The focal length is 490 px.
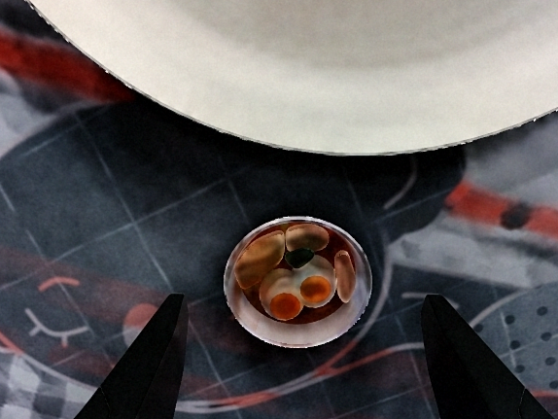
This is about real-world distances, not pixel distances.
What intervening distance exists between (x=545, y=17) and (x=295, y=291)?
0.326 ft

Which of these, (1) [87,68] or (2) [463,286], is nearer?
(1) [87,68]

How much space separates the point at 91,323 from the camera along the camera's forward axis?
170 millimetres

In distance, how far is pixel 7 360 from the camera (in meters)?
0.176

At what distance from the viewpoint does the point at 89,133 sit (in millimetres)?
147

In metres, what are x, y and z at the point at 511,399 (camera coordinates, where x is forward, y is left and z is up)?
(0.103, -0.049, -0.040)

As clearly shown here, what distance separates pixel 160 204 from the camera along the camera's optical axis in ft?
0.507

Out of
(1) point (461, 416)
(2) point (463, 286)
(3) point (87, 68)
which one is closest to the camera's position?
(1) point (461, 416)

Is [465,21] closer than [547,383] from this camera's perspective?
Yes

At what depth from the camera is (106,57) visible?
0.116m

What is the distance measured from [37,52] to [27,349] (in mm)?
103

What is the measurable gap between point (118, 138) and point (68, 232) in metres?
0.037

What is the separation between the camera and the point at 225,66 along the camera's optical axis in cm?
13.2

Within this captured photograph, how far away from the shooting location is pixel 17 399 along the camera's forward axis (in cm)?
18.2

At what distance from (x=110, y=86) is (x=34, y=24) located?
25 mm

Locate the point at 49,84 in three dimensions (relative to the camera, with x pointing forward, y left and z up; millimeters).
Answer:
(142, 66, 36)

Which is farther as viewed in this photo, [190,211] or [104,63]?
[190,211]

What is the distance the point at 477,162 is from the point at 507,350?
0.072 m

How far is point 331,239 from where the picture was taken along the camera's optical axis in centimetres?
14.4

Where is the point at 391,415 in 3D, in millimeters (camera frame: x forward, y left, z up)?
(183, -43, -78)

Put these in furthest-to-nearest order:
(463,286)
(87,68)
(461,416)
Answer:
(463,286) > (87,68) > (461,416)

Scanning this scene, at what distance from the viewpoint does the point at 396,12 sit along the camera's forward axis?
0.431ft
